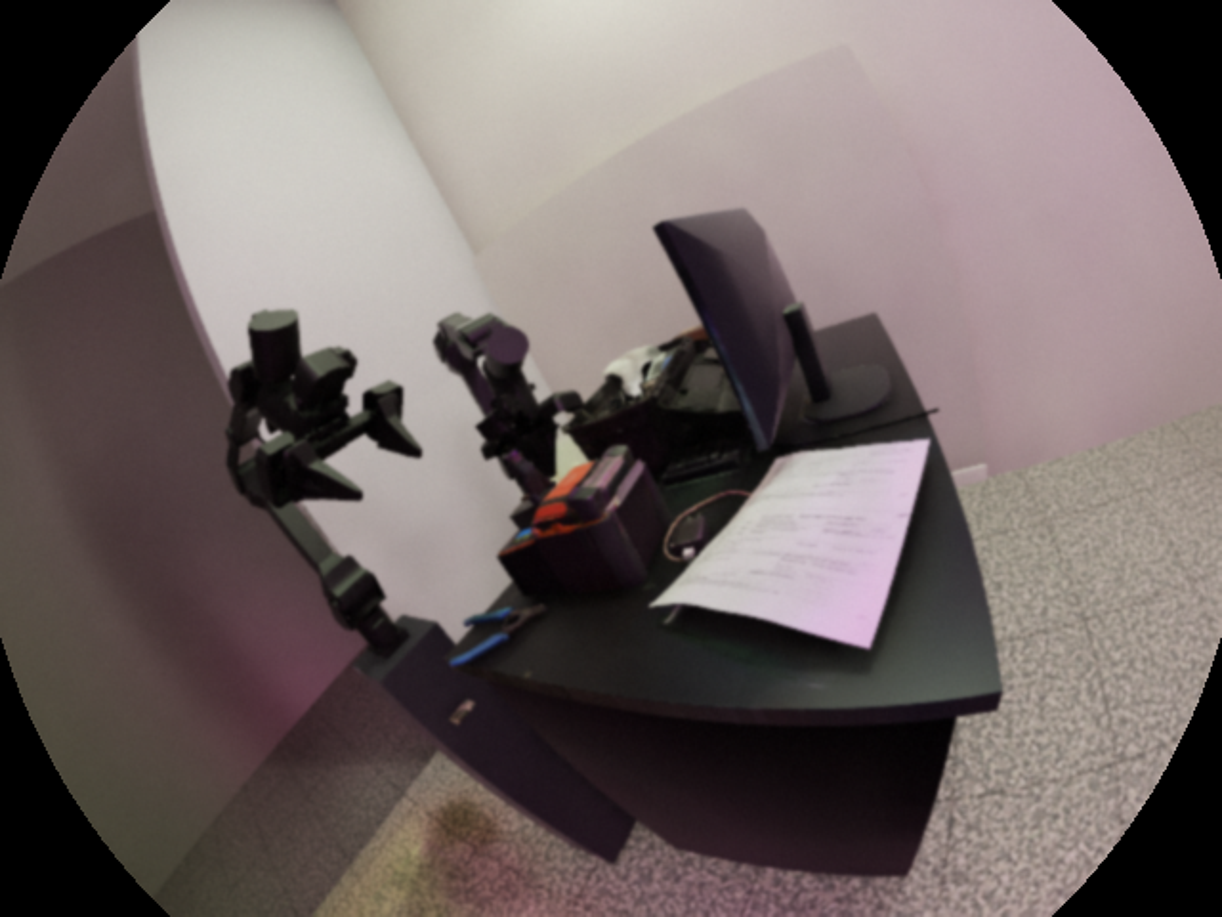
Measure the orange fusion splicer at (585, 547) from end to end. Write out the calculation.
Actual size ~ 20.6 cm
Endpoints: (545, 593), (650, 476)
Size in pixels = sqrt((650 - 545)**2 + (593 - 476)**2) = 157 px
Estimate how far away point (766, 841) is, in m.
0.488
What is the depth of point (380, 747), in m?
1.524
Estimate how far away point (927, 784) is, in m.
0.260
